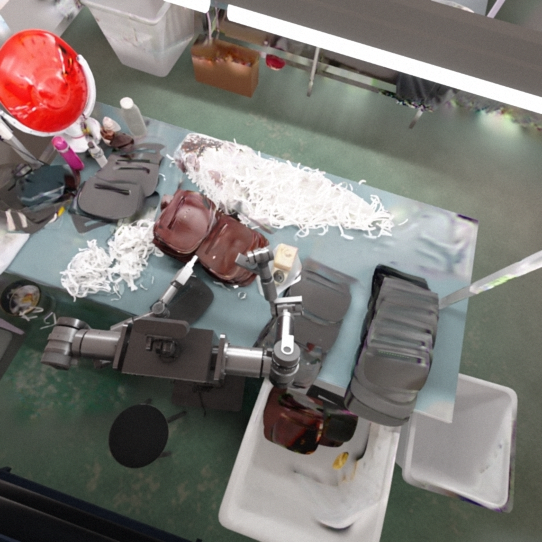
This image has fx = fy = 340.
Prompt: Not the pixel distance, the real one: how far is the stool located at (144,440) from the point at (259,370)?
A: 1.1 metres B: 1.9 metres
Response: A

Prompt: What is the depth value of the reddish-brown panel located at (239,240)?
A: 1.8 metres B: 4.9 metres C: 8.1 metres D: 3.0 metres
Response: A

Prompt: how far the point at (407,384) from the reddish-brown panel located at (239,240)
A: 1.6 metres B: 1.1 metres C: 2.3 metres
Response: B

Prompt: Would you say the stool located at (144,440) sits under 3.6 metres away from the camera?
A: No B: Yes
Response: B

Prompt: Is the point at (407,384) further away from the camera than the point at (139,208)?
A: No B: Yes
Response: A

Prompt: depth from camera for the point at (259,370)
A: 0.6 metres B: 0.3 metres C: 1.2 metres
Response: C

